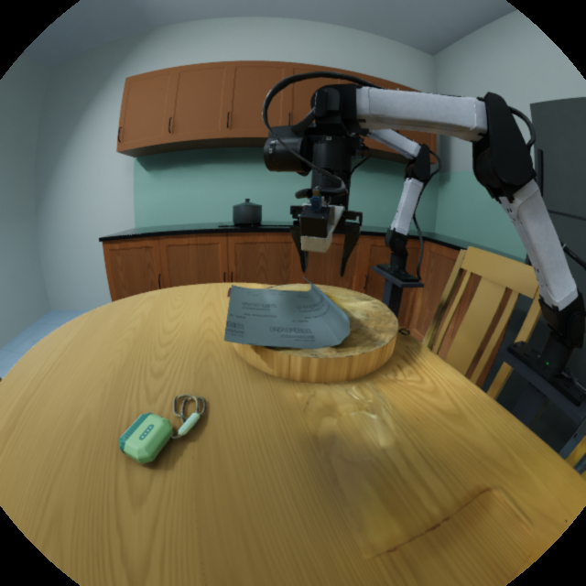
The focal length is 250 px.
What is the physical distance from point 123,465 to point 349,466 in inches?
9.06

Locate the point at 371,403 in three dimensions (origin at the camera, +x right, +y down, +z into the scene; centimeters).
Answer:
(10.0, 14.1, 28.7)

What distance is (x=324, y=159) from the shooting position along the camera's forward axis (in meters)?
0.301

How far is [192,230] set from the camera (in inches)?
58.84

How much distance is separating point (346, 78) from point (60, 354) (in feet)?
2.128

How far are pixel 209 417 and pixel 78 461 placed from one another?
172mm

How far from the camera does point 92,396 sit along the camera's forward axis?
245 mm

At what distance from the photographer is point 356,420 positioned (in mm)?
260

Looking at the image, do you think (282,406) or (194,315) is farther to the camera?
(194,315)

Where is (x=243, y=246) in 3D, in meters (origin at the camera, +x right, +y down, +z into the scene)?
(-0.329, -0.305, 1.603)

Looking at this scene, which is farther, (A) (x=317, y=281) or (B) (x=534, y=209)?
(A) (x=317, y=281)

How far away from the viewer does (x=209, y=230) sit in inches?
59.52

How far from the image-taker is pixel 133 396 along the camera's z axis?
0.869ft

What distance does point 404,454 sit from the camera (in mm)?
207

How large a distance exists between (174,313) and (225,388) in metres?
0.282

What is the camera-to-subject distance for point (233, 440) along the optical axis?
22.8 cm
